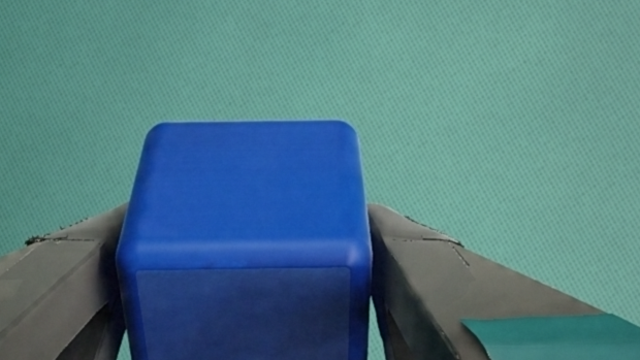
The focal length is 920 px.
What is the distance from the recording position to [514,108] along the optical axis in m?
0.319

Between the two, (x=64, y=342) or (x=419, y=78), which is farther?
(x=419, y=78)

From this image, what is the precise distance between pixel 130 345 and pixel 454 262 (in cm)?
5.4

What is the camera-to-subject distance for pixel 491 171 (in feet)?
1.045

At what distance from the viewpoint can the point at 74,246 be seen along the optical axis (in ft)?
0.471

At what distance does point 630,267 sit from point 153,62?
0.181 m

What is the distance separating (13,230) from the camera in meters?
0.333

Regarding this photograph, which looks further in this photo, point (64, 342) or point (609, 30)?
point (609, 30)

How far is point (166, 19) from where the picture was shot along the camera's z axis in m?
0.333

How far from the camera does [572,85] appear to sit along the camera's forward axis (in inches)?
12.53

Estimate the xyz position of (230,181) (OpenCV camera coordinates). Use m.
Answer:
(-0.015, 0.000, 0.151)

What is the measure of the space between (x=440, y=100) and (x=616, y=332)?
0.222 m

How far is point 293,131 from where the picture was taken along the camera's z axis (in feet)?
0.536

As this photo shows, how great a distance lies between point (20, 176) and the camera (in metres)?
0.334

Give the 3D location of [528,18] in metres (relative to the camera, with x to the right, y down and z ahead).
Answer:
(0.073, -0.057, 0.321)

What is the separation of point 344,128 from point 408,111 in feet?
0.527

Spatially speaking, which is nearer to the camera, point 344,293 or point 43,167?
point 344,293
